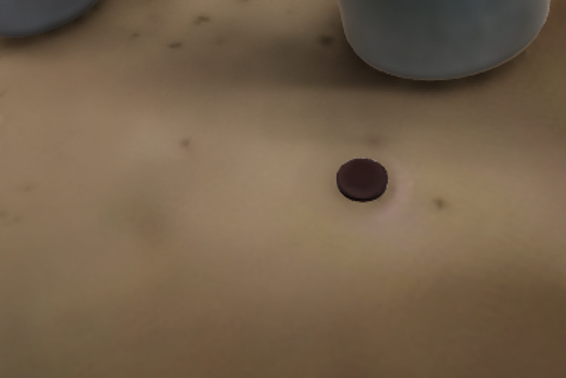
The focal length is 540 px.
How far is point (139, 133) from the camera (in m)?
0.163
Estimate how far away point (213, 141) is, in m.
0.156
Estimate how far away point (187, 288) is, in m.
0.125
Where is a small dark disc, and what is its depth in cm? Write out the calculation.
Position in the image: (356, 185)
Endpoints: (336, 179), (387, 179)
Size in pixels = 387 - 336 = 51 px
Actual size ≈ 1.3 cm
Depth = focal length · actual size / size in pixels = 540 · 1.3 / 51 = 13.8 cm
